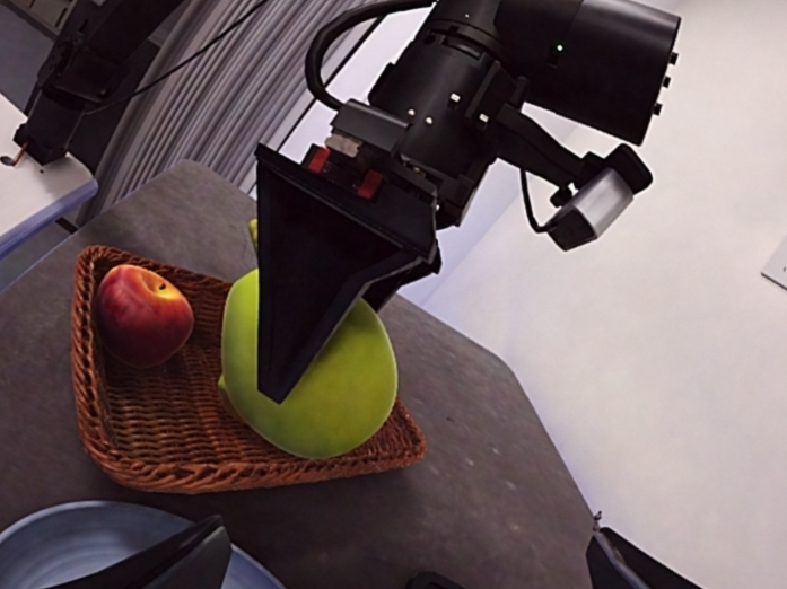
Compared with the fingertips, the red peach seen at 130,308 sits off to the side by 18.4 cm to the left.
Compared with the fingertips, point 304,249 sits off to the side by 3.6 cm to the left.
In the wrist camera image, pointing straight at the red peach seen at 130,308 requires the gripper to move up.
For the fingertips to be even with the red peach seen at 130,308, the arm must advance 15.5 cm.
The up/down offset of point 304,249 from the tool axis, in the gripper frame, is 6.5 cm up.
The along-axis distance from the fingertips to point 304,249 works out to 6.8 cm.
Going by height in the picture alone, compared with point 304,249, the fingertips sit lower.
